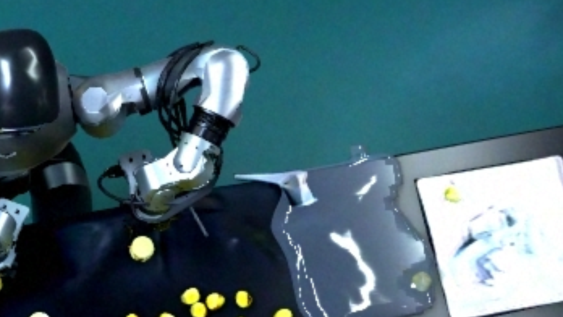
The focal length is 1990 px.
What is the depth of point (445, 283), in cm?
302.5
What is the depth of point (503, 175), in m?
3.111
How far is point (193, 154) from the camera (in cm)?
274.3
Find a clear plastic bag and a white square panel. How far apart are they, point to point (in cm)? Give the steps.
Clear plastic bag: pixel (337, 257), depth ≈ 299.2 cm
White square panel: pixel (503, 230), depth ≈ 307.0 cm
Difference in the image plane ≈ 26.8 cm
Depth difference = 307.0 − 299.2 = 7.8 cm
Total distance = √(difference in the image plane² + depth difference²) = √(26.8² + 7.8²) = 27.9 cm
